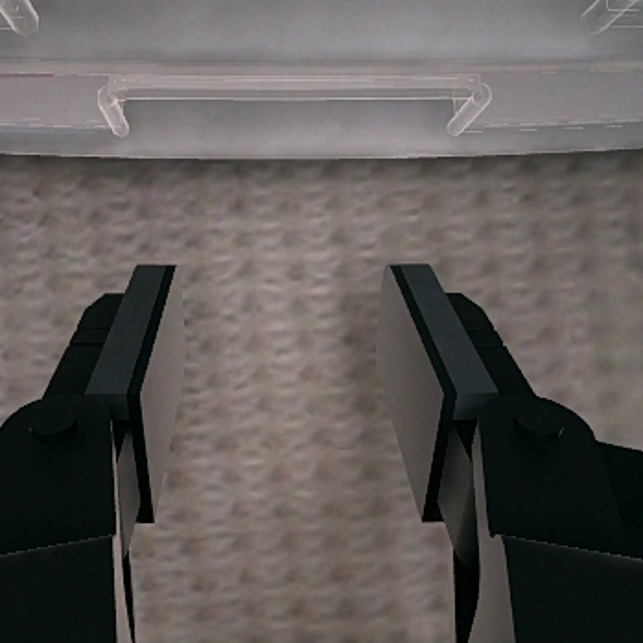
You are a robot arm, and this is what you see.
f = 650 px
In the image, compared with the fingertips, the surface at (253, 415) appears lower.
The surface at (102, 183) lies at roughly 156 millimeters from the camera.
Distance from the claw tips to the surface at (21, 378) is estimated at 78 millimeters.
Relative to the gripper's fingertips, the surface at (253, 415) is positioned 5 millimeters to the left, 42 millimeters down and 28 millimeters forward.
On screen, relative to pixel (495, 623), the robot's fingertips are higher.
